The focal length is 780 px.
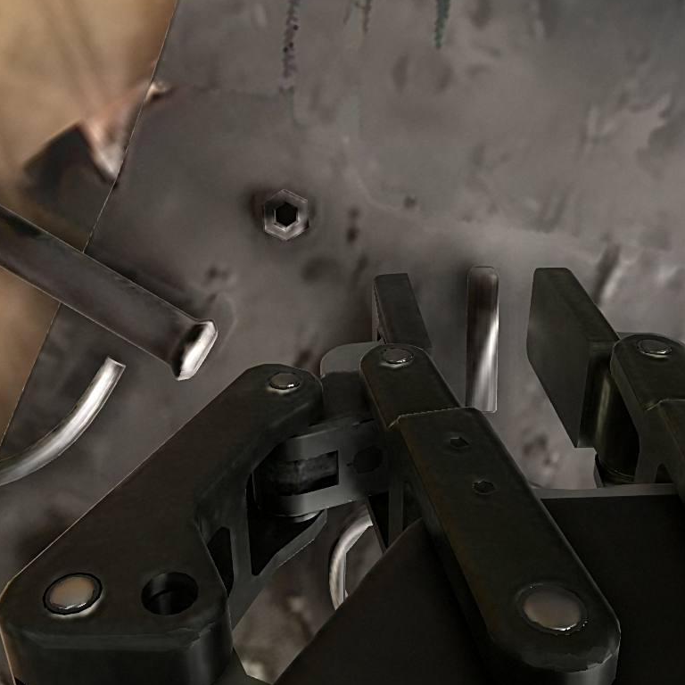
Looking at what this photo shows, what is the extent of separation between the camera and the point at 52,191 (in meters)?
0.180

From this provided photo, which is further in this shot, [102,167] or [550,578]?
[102,167]

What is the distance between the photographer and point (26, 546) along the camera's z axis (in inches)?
7.59

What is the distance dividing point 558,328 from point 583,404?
0.060ft

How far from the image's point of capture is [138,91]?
0.176 m

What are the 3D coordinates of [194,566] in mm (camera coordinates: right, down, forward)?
(-16, 24, 84)

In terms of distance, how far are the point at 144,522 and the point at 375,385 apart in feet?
0.136

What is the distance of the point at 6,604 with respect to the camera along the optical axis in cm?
7.9

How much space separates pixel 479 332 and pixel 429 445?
3.37 inches

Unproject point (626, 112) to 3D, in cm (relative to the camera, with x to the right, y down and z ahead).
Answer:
(6.4, -5.2, 17.8)

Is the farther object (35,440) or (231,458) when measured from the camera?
(35,440)

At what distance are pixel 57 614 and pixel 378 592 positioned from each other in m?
0.033

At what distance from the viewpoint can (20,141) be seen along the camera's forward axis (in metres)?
0.177

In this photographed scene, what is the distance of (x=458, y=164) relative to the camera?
17.9 centimetres

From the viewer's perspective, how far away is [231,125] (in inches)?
6.87

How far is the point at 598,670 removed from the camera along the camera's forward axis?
68 mm

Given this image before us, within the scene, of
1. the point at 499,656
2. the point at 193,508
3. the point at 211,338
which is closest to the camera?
the point at 499,656

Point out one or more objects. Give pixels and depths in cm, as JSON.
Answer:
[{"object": "grey metal rod", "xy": [478, 349], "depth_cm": 17.8}, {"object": "small hex nut", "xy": [283, 195], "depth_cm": 17.1}]
